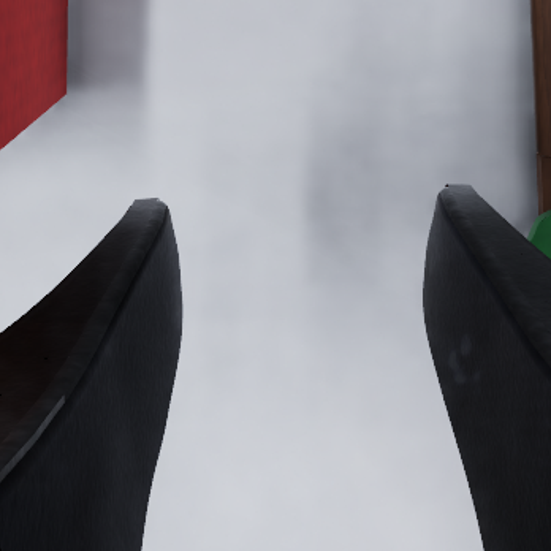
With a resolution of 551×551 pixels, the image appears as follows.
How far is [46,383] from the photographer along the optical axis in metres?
0.07

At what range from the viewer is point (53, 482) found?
67mm

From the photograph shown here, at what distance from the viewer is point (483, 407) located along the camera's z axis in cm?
9.4

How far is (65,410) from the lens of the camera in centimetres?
7.1

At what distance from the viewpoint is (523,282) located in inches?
3.41

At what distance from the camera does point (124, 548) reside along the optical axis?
9.2 cm

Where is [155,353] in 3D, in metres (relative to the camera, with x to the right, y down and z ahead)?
(-0.015, 0.010, 0.106)

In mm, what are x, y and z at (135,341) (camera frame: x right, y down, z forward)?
(-16, 7, 96)

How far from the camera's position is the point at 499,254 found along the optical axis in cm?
9.2

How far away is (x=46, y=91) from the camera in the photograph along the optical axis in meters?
0.20

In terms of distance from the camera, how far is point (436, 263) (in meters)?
0.11

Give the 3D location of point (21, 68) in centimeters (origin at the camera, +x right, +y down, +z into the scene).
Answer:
(-5.5, -4.5, 17.2)
